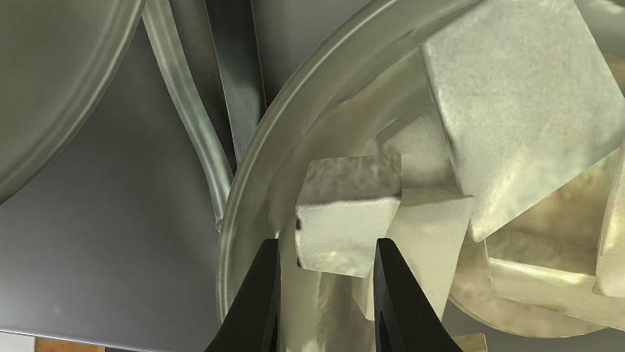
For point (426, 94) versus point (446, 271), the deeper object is point (426, 94).
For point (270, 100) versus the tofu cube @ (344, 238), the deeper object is point (270, 100).
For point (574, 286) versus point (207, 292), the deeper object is point (207, 292).
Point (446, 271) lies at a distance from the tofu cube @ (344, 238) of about 3 cm.
